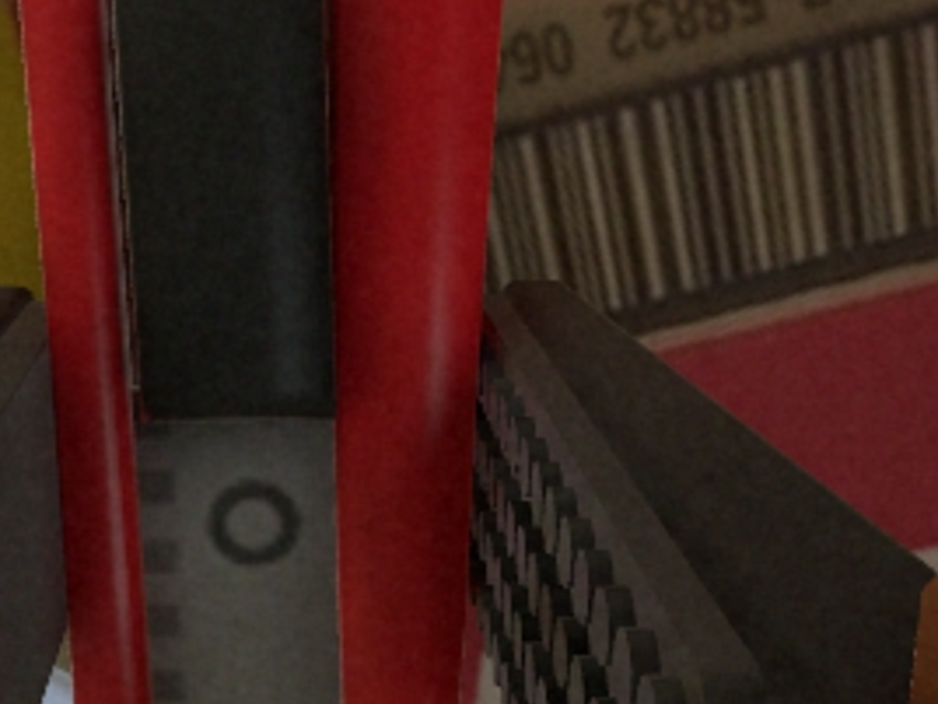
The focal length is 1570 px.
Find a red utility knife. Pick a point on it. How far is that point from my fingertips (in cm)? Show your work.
Where the fingertips would meet: pixel (269, 438), depth ≈ 11.1 cm
Red utility knife: pixel (274, 267), depth ≈ 9.1 cm
Forward = object depth - fingertip depth = 9.1 - 11.1 = -2.0 cm
Right of the fingertips ≈ 0.0 cm
Down from the fingertips ≈ -1.0 cm
Distance = √(forward² + right² + down²) = √((-2.0)² + 0.0² + (-1.0)²) = 2.2 cm
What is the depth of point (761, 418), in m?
0.156
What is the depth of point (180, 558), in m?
0.104
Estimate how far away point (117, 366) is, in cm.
9.7
